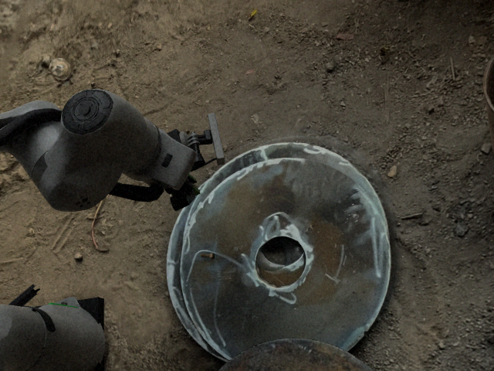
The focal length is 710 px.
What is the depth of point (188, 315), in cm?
127.1
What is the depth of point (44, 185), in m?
0.970
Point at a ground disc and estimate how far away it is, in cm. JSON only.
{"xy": [267, 150], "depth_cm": 129.3}
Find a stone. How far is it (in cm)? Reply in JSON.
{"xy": [58, 70], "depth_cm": 156.1}
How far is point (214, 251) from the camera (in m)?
1.263
